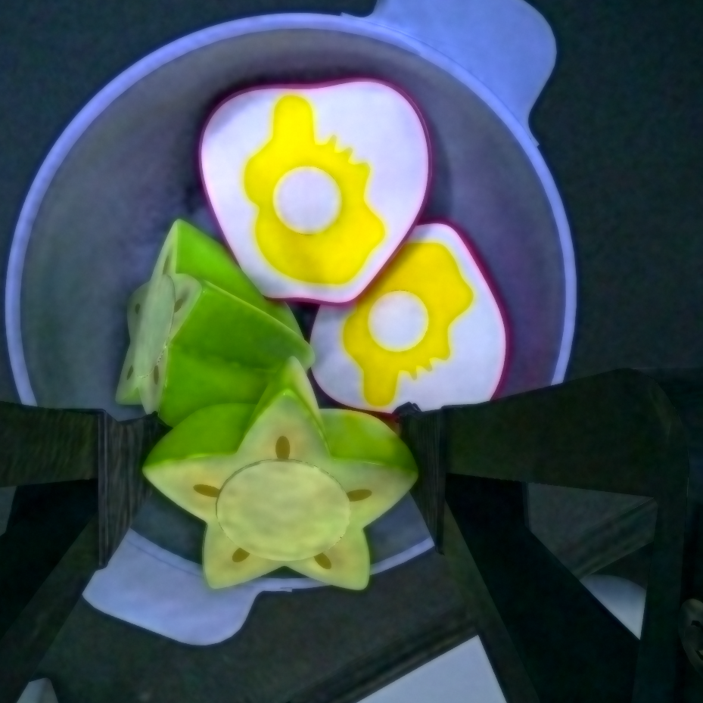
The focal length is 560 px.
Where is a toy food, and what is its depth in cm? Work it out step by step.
Pixel: (326, 208)
Edge pixels: (308, 83), (328, 305)
Size in pixels = sqrt((328 - 308)^2 + (305 - 83)^2) = 223 px
Actual size: about 5.2 cm
Distance from the camera = focal length * actual size / size in pixels = 560 * 5.2 / 223 = 13.1 cm
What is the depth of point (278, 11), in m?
0.15
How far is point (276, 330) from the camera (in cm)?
12.8
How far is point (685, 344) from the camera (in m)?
0.20
